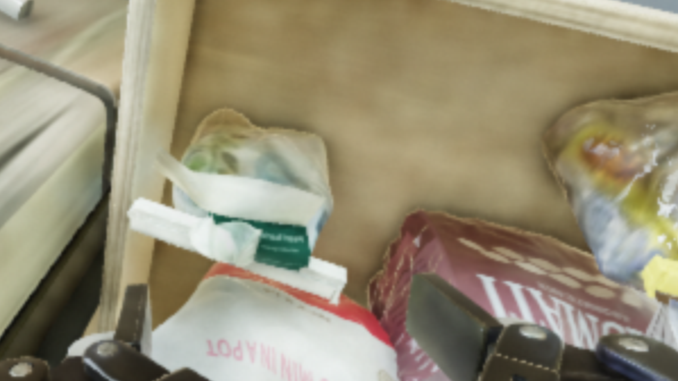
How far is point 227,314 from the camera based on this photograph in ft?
0.81

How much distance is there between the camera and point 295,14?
268mm

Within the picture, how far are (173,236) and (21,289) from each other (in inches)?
3.13

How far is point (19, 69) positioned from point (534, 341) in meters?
0.28

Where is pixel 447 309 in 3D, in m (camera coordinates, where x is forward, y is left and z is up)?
(0.148, -0.027, -0.034)

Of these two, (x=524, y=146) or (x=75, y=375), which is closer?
(x=75, y=375)

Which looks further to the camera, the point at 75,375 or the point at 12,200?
the point at 12,200

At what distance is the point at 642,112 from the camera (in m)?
0.29

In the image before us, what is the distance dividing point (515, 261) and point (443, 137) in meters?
0.08

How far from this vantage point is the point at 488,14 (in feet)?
0.92

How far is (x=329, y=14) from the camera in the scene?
0.27 metres

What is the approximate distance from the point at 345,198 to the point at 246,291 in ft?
0.29

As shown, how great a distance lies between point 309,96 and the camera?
289 mm

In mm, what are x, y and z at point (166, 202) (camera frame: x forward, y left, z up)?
(312, 120, -8)

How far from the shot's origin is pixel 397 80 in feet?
0.95

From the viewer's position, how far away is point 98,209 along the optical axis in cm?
30.8

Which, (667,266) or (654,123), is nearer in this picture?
(667,266)

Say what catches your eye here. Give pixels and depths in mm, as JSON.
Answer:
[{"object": "small crumpled bag", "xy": [236, 187], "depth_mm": 196}, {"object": "clipped snack bag", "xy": [651, 162], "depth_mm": 274}]
